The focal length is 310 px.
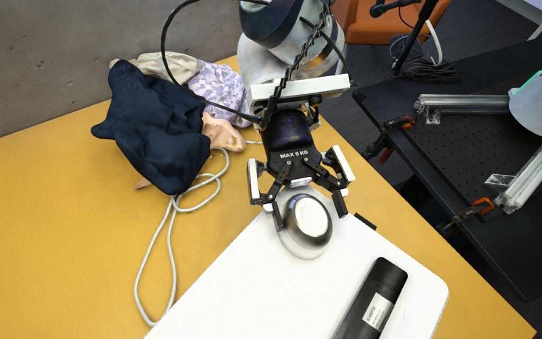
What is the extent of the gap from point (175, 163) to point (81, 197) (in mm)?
211

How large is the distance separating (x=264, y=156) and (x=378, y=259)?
365mm

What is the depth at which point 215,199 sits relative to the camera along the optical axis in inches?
25.03

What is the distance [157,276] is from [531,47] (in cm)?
135.3

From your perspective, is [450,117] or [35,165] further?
[450,117]

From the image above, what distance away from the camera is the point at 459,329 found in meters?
0.54

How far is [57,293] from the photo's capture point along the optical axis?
51.4 centimetres

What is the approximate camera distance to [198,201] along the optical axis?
629mm

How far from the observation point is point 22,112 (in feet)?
2.16

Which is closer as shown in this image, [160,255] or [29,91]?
[160,255]

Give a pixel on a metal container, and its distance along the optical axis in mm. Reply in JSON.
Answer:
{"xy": [307, 242], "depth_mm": 389}

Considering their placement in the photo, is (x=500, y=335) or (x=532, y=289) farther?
(x=532, y=289)

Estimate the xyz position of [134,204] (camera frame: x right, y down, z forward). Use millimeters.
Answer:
(-269, 70, 613)

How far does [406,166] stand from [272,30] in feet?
4.86

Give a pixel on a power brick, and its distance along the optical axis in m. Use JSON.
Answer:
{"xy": [379, 292], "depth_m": 0.388}

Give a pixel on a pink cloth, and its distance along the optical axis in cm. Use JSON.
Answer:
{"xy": [219, 137], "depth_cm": 68.1}

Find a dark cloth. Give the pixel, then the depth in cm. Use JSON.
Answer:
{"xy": [170, 159], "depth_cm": 57.0}

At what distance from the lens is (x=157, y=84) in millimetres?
638

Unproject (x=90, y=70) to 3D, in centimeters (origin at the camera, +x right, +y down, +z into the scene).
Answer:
(-39.6, -21.8, 68.1)

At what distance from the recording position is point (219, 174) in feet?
2.15

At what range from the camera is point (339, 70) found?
1.85m
